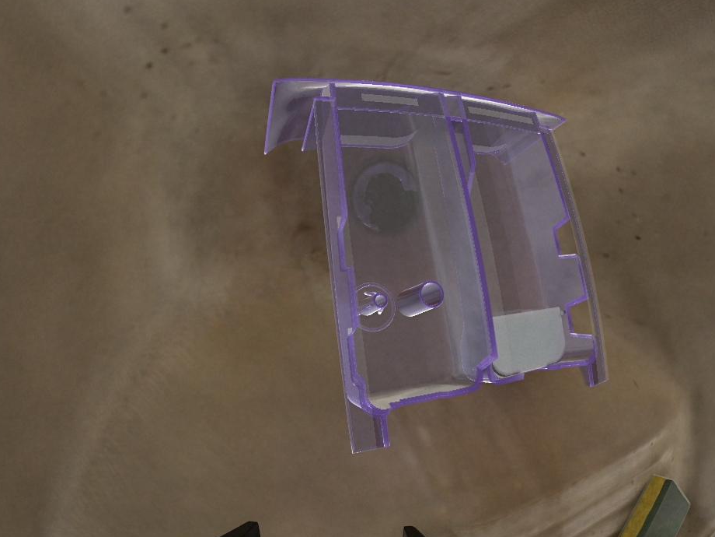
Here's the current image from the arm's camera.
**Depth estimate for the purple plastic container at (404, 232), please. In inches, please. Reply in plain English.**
From the viewpoint of this photo, the purple plastic container at (404, 232) is 10.2 inches away.

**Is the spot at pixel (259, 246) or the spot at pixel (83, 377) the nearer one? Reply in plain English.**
The spot at pixel (259, 246) and the spot at pixel (83, 377) differ in depth, and the closer of them is the spot at pixel (83, 377).

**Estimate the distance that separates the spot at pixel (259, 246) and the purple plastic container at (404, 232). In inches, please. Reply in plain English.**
The 3D distance between the spot at pixel (259, 246) and the purple plastic container at (404, 232) comes to 4.6 inches.

